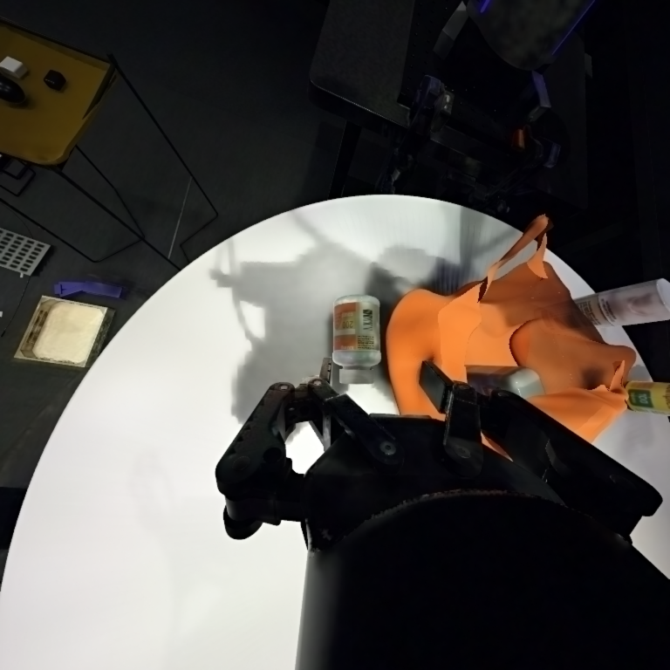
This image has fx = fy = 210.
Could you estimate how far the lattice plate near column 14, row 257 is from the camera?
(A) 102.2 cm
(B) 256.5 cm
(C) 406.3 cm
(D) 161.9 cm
A
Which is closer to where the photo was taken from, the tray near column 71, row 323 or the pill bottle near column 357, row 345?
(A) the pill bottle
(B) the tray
A
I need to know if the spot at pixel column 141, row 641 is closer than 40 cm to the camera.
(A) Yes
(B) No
A
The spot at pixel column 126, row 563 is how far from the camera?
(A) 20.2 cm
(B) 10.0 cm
A
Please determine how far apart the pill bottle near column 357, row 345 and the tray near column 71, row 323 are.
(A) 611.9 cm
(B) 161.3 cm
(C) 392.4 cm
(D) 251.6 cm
B
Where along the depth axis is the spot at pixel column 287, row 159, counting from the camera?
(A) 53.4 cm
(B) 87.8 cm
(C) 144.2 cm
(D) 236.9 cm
C
